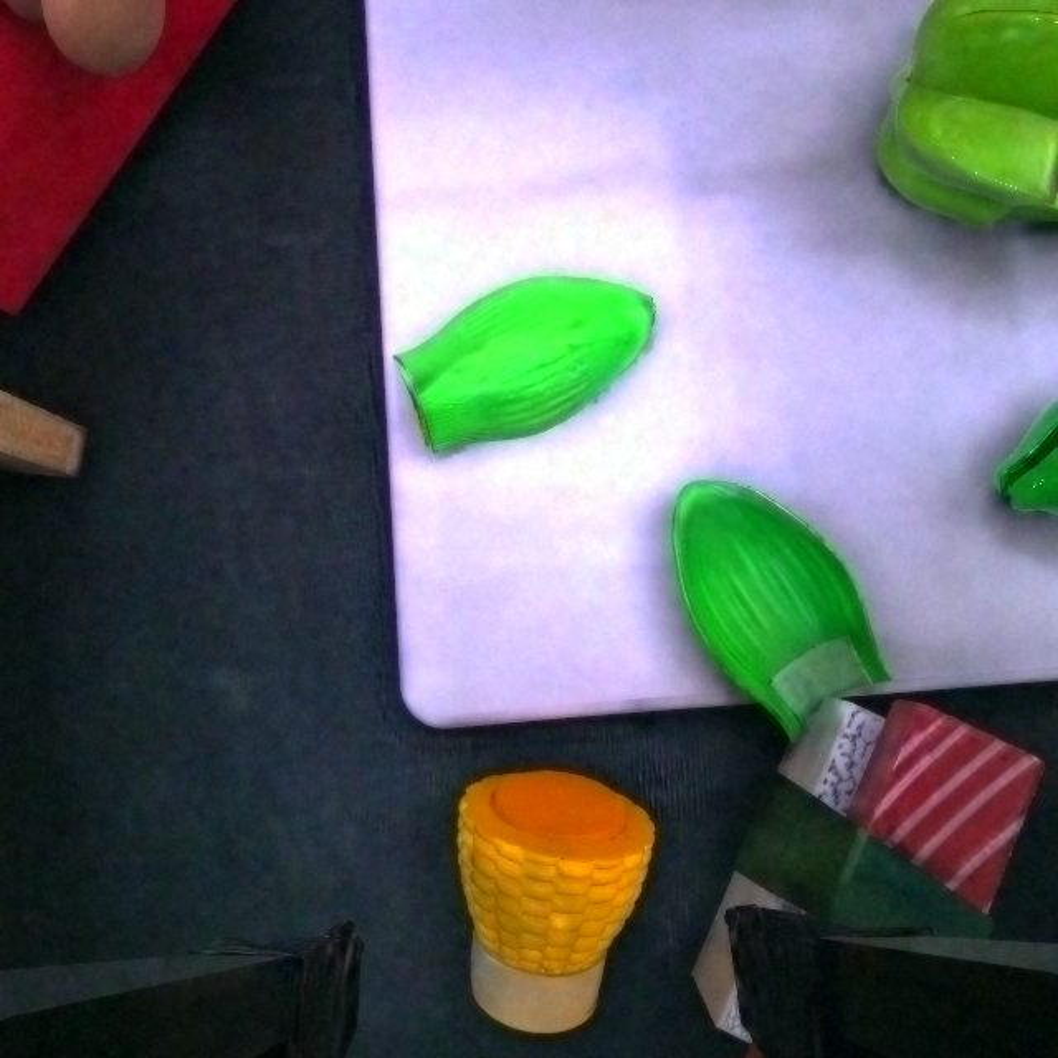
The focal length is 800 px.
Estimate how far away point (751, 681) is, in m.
0.167
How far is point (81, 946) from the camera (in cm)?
17.6
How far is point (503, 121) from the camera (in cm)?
19.2
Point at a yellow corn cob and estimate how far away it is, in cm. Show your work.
Location: (589, 867)
Edge pixels: (468, 901), (634, 901)
Apparent size = 634 - 468 = 166 px
Real size ~ 3.2 cm
Distance from the camera = focal length * real size / apparent size = 800 * 3.2 / 166 = 15.4 cm
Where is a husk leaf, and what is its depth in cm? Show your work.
Location: (481, 387)
Edge pixels: (411, 399), (656, 311)
Apparent size = sqrt((656 - 411)**2 + (399 - 311)**2) = 260 px
Real size ~ 5.8 cm
Distance from the camera = focal length * real size / apparent size = 800 * 5.8 / 260 = 17.8 cm
